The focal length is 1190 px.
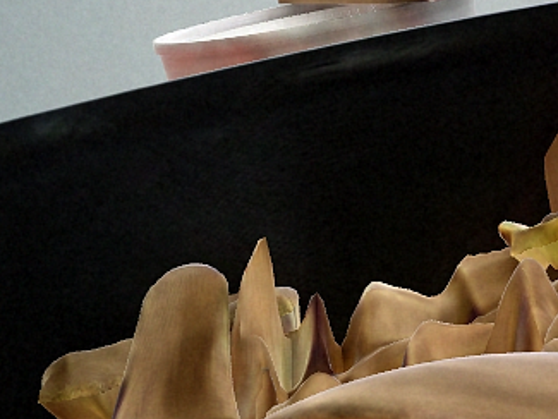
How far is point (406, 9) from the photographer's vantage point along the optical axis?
1.02m

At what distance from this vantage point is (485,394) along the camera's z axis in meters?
0.12

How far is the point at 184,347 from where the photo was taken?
214mm

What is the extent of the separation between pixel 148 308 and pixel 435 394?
0.353 ft

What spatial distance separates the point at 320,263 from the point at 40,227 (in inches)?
2.70

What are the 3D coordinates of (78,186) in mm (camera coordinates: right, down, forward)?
(-45, -5, 279)

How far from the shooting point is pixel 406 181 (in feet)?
0.98

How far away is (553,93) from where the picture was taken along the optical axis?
0.29 m

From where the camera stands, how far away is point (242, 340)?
221 millimetres

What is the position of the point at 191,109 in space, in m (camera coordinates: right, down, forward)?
(-0.021, -0.024, 0.291)

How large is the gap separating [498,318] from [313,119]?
0.378 feet

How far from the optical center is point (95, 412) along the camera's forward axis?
25.4 centimetres

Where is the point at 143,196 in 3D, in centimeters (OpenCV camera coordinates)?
(-3.2, -0.3, 28.6)

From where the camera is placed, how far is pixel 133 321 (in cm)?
28.7

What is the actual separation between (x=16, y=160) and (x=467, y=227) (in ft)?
0.36

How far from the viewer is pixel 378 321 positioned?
0.757 feet
